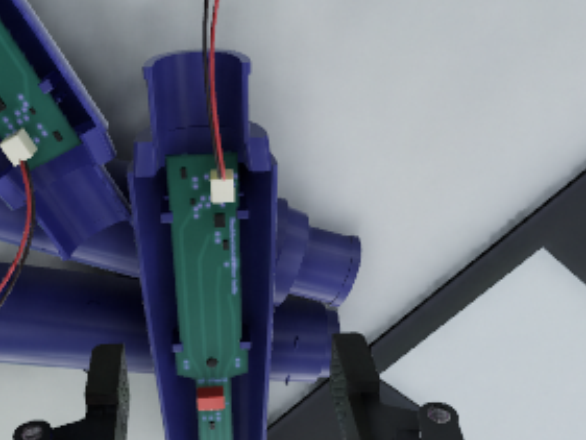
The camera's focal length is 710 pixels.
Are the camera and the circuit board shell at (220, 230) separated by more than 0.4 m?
no
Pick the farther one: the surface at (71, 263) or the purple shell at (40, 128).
the surface at (71, 263)
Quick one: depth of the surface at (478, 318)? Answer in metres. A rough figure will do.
Close to 0.26 m.
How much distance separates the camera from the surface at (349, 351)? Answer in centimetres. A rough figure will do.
About 17 cm.
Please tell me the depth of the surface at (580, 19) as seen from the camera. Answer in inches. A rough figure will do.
Looks like 8 in.
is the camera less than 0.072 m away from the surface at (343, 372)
no
